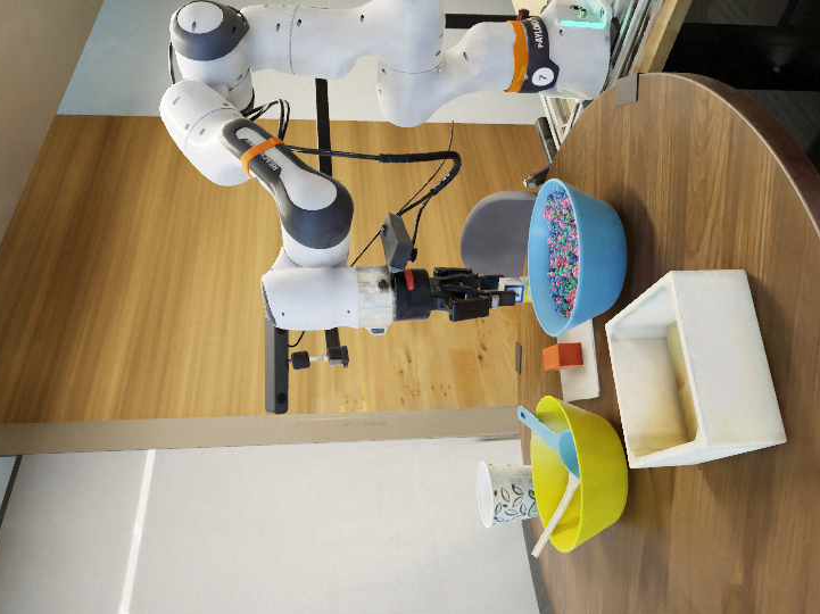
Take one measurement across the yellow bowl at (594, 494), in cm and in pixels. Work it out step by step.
Physical span: about 13.8 cm
Edges: (576, 407), (592, 536)
Span in the image = sqrt((592 - 576)^2 + (536 - 407)^2) = 130 px
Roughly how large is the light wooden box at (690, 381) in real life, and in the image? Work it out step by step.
Physical span: about 14.9 cm
Edges: (665, 275), (710, 460)
Span in the image = sqrt((710 - 665)^2 + (460 - 275)^2) = 190 px
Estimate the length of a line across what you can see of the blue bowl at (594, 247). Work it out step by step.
Physical span: about 14.4 cm
Edges: (577, 188), (577, 326)
Span in the image = 326 - 188 = 138 px
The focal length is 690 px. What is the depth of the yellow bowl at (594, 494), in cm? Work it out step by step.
Distance = focal length * physical span / span in the image = 690 * 13.8 / 130 = 73.2 cm
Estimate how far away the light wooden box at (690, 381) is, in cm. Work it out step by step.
Distance = focal length * physical span / span in the image = 690 * 14.9 / 190 = 54.1 cm
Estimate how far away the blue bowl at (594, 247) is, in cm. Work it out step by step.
Distance = focal length * physical span / span in the image = 690 * 14.4 / 138 = 72.0 cm
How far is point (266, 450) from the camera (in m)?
2.433
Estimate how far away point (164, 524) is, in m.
2.229
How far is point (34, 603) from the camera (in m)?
2.042
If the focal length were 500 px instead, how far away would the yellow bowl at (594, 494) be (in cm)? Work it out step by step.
Distance = focal length * physical span / span in the image = 500 * 13.8 / 130 = 53.1 cm
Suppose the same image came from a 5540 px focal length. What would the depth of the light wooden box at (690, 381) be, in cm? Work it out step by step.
Distance = focal length * physical span / span in the image = 5540 * 14.9 / 190 = 434.5 cm
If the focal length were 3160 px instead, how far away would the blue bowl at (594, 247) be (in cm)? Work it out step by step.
Distance = focal length * physical span / span in the image = 3160 * 14.4 / 138 = 329.7 cm
